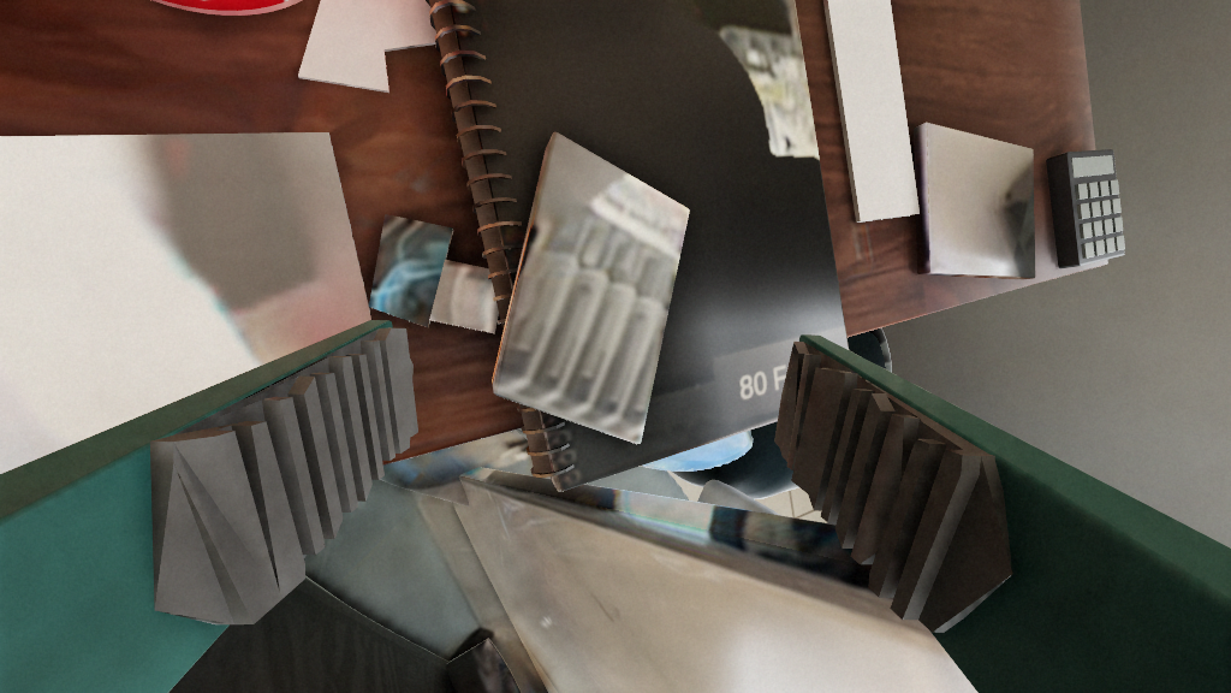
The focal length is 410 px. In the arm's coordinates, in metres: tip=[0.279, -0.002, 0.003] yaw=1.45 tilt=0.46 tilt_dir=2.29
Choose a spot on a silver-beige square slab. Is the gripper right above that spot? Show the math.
Silver-beige square slab: at (975, 229)
Where the gripper would land: (544, 371)
Offset right in the picture ≈ 0.282 m
Offset up in the picture ≈ 0.094 m
Picture right, in the arm's axes = (cos(yaw), sin(yaw)) = (cos(1.45), sin(1.45)) = (0.121, 0.993)
Picture up, in the arm's axes = (-sin(yaw), cos(yaw)) = (-0.993, 0.121)
Move = offset right · picture right + offset up · picture up = 0.282 · (0.121, 0.993) + 0.094 · (-0.993, 0.121) = (-0.059, 0.291) m
New position = tip + move = (0.279, -0.002) + (-0.059, 0.291) = (0.220, 0.289) m
Distance to move = √((-0.059)² + 0.291²) = 0.297 m
Lined up (within 0.02 m)? 0.297 ≥ 0.02, so no
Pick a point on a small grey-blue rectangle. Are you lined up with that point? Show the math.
Small grey-blue rectangle: at (422, 250)
Where the gripper would land: (544, 371)
Offset right in the picture ≈ -0.041 m
Offset up in the picture ≈ 0.041 m
Picture right, in the arm's axes = (cos(yaw), sin(yaw)) = (cos(1.45), sin(1.45)) = (0.121, 0.993)
Picture up, in the arm's axes = (-sin(yaw), cos(yaw)) = (-0.993, 0.121)
Move = offset right · picture right + offset up · picture up = -0.041 · (0.121, 0.993) + 0.041 · (-0.993, 0.121) = (-0.046, -0.036) m
New position = tip + move = (0.279, -0.002) + (-0.046, -0.036) = (0.233, -0.038) m
Distance to move = √((-0.046)² + (-0.036)²) = 0.058 m
Lined up (within 0.02 m)? 0.058 ≥ 0.02, so no
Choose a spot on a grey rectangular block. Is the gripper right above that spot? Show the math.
Grey rectangular block: at (607, 313)
Where the gripper would land: (544, 371)
Offset right in the picture ≈ 0.022 m
Offset up in the picture ≈ 0.021 m
Picture right, in the arm's axes = (cos(yaw), sin(yaw)) = (cos(1.45), sin(1.45)) = (0.121, 0.993)
Picture up, in the arm's axes = (-sin(yaw), cos(yaw)) = (-0.993, 0.121)
Move = offset right · picture right + offset up · picture up = 0.022 · (0.121, 0.993) + 0.021 · (-0.993, 0.121) = (-0.018, 0.024) m
New position = tip + move = (0.279, -0.002) + (-0.018, 0.024) = (0.261, 0.022) m
Distance to move = √((-0.018)² + 0.024²) = 0.030 m
Lined up (within 0.02 m)? 0.030 ≥ 0.02, so no
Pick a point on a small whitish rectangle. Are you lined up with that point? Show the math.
Small whitish rectangle: at (461, 290)
Where the gripper would land: (544, 371)
Offset right in the picture ≈ -0.028 m
Offset up in the picture ≈ 0.028 m
Picture right, in the arm's axes = (cos(yaw), sin(yaw)) = (cos(1.45), sin(1.45)) = (0.121, 0.993)
Picture up, in the arm's axes = (-sin(yaw), cos(yaw)) = (-0.993, 0.121)
Move = offset right · picture right + offset up · picture up = -0.028 · (0.121, 0.993) + 0.028 · (-0.993, 0.121) = (-0.031, -0.024) m
New position = tip + move = (0.279, -0.002) + (-0.031, -0.024) = (0.248, -0.026) m
Distance to move = √((-0.031)² + (-0.024)²) = 0.039 m
Lined up (within 0.02 m)? 0.039 ≥ 0.02, so no
